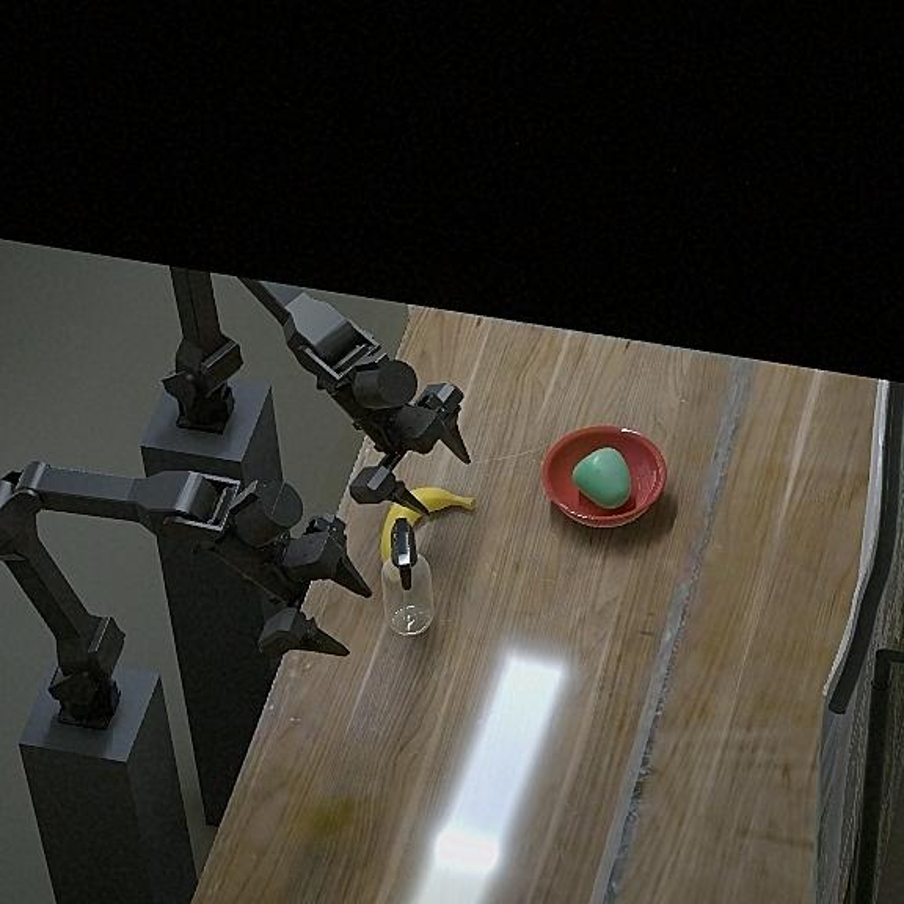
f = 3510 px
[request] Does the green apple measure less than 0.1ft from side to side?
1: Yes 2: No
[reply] 2
